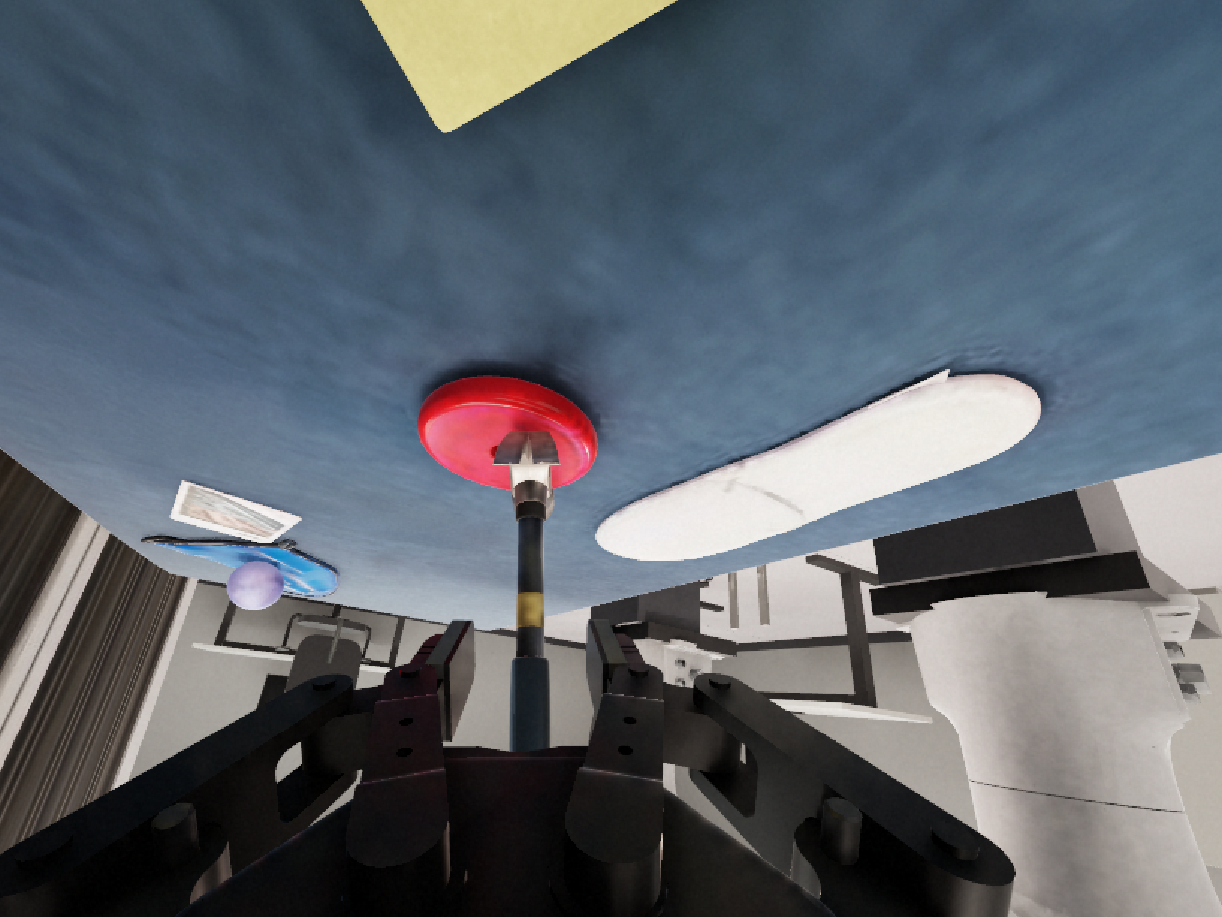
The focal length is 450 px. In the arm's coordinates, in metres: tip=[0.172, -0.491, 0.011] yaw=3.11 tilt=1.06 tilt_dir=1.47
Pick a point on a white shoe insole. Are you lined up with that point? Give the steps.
White shoe insole: pixel (766, 485)
Spot straight below the gripper: (553, 459)
Error right in the picture ≈ 0.120 m
Error up in the picture ≈ -0.074 m
Picture right, in the arm's axes = (cos(yaw), sin(yaw)) = (cos(3.11), sin(3.11)) = (-1.000, 0.032)
Picture up, in the arm's axes = (-sin(yaw), cos(yaw)) = (-0.032, -1.000)
Move = error right × picture right + error up × picture up = 0.120 × (-1.000, 0.032) + (-0.074) × (-0.032, -1.000) = (-0.118, 0.078) m
Goal = tip + move = (0.172, -0.491) + (-0.118, 0.078) = (0.054, -0.413) m
Distance to move = √((-0.118)² + 0.078²) = 0.141 m
Lined up (within 0.02 m)? 0.141 ≥ 0.02, so no
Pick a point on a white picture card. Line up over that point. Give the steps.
White picture card: pixel (216, 506)
Spot straight below the gripper: (553, 459)
Error right in the picture ≈ -0.311 m
Error up in the picture ≈ -0.226 m
Picture right, in the arm's axes = (cos(yaw), sin(yaw)) = (cos(3.11), sin(3.11)) = (-1.000, 0.032)
Picture up, in the arm's axes = (-sin(yaw), cos(yaw)) = (-0.032, -1.000)
Move = error right × picture right + error up × picture up = -0.311 × (-1.000, 0.032) + (-0.226) × (-0.032, -1.000) = (0.318, 0.216) m
Goal = tip + move = (0.172, -0.491) + (0.318, 0.216) = (0.490, -0.275) m
Distance to move = √(0.318² + 0.216²) = 0.384 m
Lined up before the move (within 0.02 m)? 0.384 ≥ 0.02, so no
